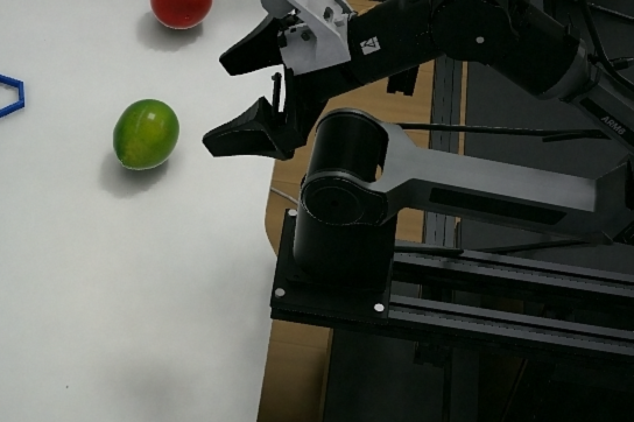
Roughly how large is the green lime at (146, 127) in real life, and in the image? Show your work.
Physical span ≈ 7.5 cm
Opposite edges: (146, 99), (146, 169)
Apparent span = 169 - 99 = 70 px
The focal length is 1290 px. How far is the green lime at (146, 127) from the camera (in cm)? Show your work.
Depth = focal length * physical span / apparent span = 1290 * 7.5 / 70 = 138.2 cm
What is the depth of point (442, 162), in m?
1.132
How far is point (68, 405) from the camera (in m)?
1.197
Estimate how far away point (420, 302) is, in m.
1.237
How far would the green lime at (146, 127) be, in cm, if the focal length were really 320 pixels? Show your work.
Depth = focal length * physical span / apparent span = 320 * 7.5 / 70 = 34.3 cm
